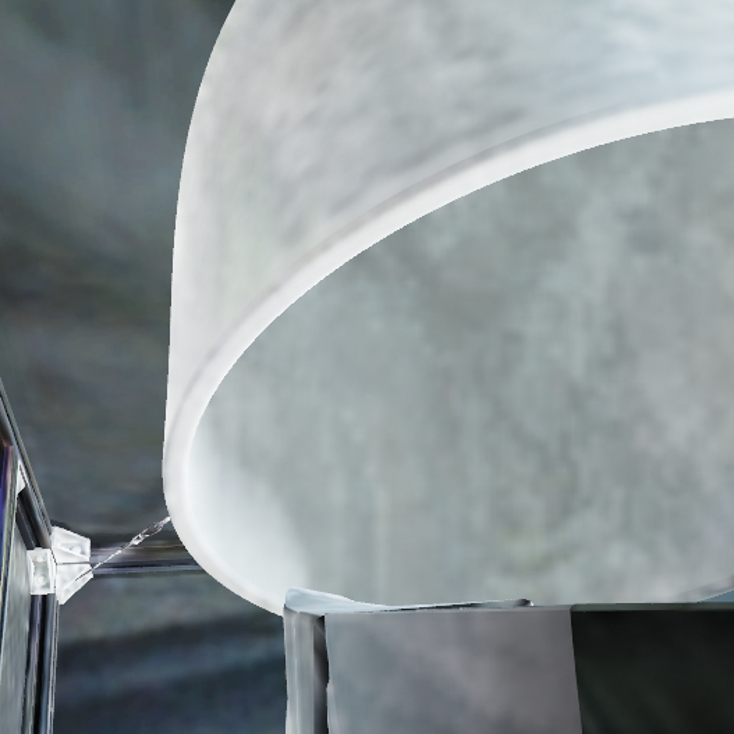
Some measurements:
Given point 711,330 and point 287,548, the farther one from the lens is point 711,330.
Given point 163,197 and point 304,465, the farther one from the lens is point 163,197.
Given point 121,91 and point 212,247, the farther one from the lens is point 121,91.
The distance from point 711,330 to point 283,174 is 11.9 cm.
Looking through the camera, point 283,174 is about 11.3 cm away.
